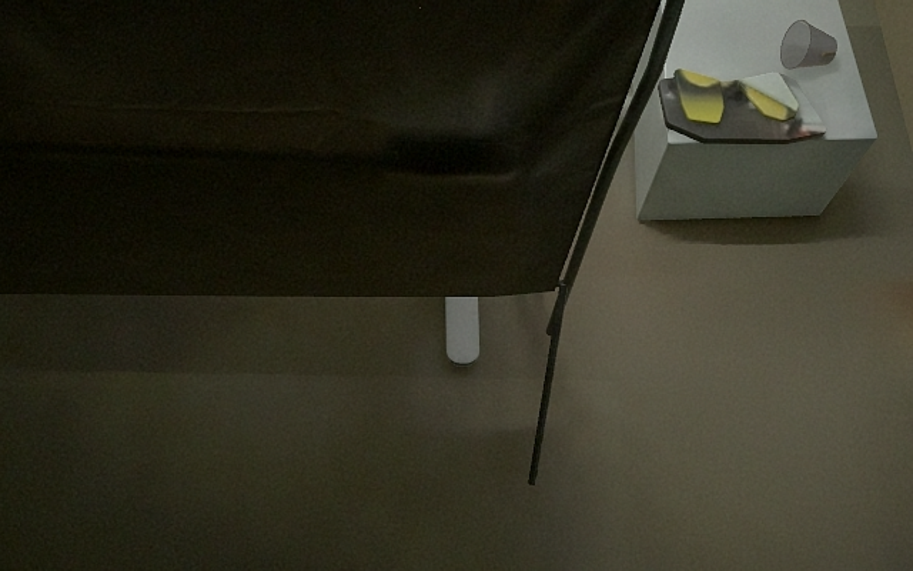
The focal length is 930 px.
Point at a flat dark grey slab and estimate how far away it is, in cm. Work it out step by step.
Location: (761, 120)
Edge pixels: (660, 104), (815, 111)
Apparent size = √((815 - 660)² + (111 - 104)²) = 155 px
Physical size ≈ 32.4 cm
Depth = focal length · physical size / apparent size = 930 · 32.4 / 155 = 194.4 cm
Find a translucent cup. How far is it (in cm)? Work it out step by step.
Location: (806, 39)
Edge pixels: (781, 44), (837, 44)
Apparent size = 837 - 781 = 56 px
Physical size ≈ 11.4 cm
Depth = focal length · physical size / apparent size = 930 · 11.4 / 56 = 189.3 cm
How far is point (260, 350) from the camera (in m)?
2.022
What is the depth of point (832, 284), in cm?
214.0
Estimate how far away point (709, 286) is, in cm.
212.8
